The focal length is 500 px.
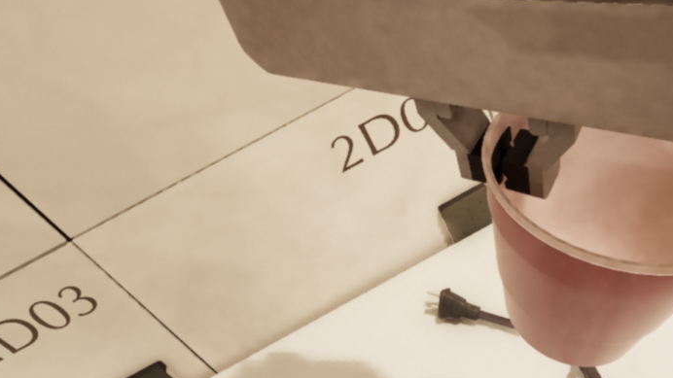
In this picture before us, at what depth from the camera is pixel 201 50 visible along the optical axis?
0.38 metres

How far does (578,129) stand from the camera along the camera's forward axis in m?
0.14

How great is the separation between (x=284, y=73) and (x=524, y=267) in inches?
4.41

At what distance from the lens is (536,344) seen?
206 millimetres

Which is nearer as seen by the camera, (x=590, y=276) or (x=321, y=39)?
(x=590, y=276)

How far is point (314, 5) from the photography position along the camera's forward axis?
0.502ft

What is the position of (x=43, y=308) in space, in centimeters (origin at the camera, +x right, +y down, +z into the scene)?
(-25.8, 10.5, 47.5)

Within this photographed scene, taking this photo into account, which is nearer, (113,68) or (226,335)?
(113,68)

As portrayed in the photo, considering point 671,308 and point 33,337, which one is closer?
point 671,308

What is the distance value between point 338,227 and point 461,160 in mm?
327

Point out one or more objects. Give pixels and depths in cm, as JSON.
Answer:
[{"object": "black power cord", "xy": [593, 377], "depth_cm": 33.8}]

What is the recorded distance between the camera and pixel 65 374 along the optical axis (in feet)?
1.71

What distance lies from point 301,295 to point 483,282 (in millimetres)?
189

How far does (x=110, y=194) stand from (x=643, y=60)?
0.41m

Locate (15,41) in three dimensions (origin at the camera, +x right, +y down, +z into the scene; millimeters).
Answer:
(-218, -102, 354)

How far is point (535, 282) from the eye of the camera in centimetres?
16.3

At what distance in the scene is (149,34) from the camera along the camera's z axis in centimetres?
36.9

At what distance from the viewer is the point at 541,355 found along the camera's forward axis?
0.41 metres
